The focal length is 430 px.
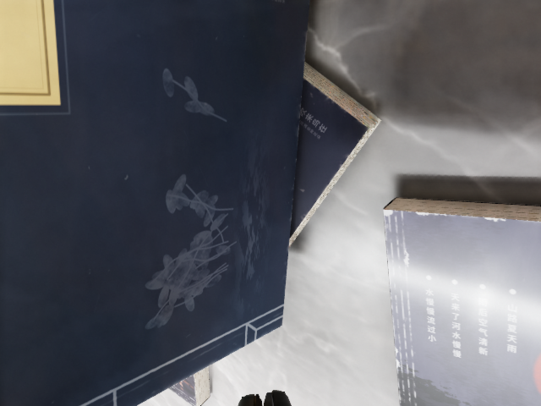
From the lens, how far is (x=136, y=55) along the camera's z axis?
0.322ft

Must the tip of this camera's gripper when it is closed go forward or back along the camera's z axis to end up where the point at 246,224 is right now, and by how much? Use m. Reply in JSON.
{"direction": "forward", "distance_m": 0.043}

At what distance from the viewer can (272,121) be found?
0.448ft

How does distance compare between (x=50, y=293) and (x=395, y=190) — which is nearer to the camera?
(x=50, y=293)

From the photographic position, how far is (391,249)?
0.14 metres

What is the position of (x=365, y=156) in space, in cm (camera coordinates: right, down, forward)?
(3.4, -1.6, 15.2)

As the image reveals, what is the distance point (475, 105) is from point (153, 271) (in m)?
0.10

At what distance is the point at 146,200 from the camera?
0.11 m

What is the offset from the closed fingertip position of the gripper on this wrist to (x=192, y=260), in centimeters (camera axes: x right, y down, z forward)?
(-2.1, -3.1, 3.0)

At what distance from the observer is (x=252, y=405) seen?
8.9cm

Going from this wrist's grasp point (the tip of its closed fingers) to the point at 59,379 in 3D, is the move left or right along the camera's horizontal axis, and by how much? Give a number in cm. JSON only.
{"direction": "left", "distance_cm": 5.0}

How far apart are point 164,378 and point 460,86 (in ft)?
0.41

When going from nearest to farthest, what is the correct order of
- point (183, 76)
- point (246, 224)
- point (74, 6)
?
point (74, 6) → point (183, 76) → point (246, 224)

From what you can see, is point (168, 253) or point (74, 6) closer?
point (74, 6)

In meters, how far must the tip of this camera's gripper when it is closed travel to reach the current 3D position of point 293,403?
0.14

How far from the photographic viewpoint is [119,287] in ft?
0.36

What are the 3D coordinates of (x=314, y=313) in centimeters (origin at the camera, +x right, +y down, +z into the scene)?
(2.0, 5.0, 19.4)

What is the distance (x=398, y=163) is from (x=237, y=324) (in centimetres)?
7.8

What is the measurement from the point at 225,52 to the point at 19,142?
2.24 inches

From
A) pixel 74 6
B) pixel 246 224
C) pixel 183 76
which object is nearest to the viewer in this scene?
pixel 74 6

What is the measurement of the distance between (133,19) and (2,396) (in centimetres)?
8.8

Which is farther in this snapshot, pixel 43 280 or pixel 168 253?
pixel 168 253

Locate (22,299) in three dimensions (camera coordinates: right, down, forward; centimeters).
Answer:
(-5.4, 2.1, 9.3)

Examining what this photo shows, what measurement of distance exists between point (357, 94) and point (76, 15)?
0.09 meters

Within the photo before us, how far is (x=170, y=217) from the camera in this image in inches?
4.58

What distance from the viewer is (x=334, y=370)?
0.656ft

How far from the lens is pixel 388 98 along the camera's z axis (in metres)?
0.14
